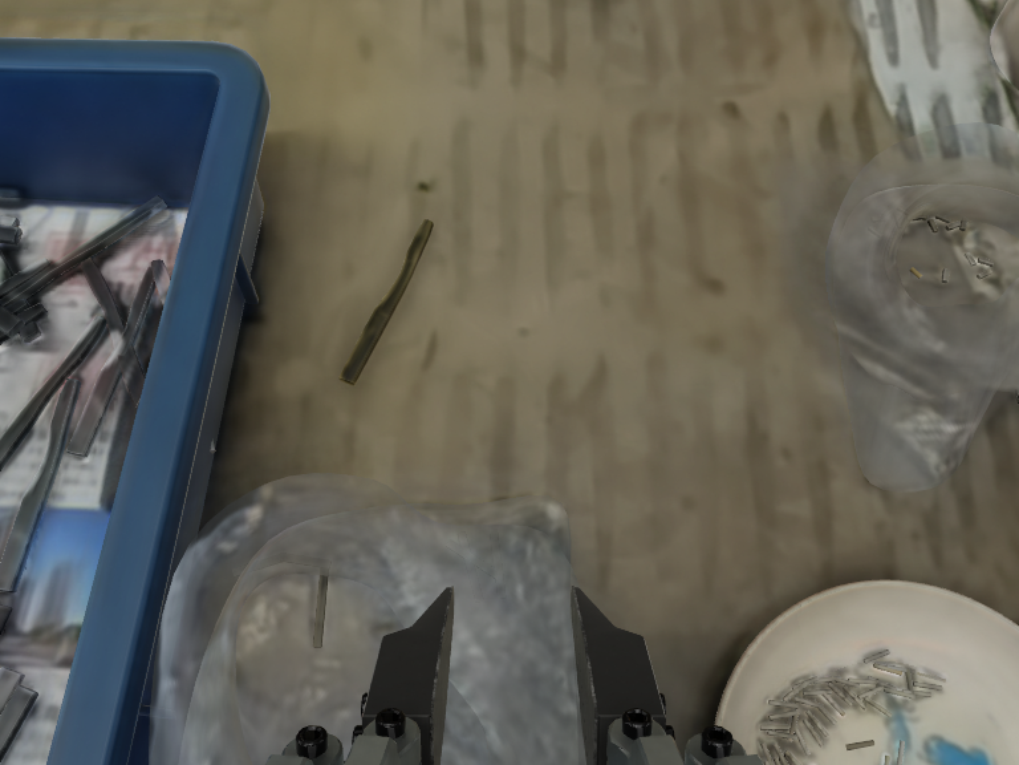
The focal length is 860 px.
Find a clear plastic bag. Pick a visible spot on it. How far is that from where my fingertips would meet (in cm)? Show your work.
Where the fingertips would meet: pixel (512, 595), depth: about 21.4 cm
Clear plastic bag: pixel (926, 348), depth: about 30.0 cm
Ahead = object depth - fingertip depth = 30.0 - 21.4 = 8.6 cm
Right of the fingertips: about 14.5 cm
Down from the fingertips: about -6.5 cm
Distance = sqrt(ahead^2 + right^2 + down^2) = sqrt(8.6^2 + 14.5^2 + (-6.5)^2) = 18.1 cm
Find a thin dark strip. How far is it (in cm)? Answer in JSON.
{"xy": [390, 303], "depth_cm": 33.9}
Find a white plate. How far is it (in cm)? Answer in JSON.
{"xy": [914, 627], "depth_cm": 28.4}
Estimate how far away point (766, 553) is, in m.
0.30
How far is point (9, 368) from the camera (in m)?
0.32
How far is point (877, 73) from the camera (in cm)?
39.2
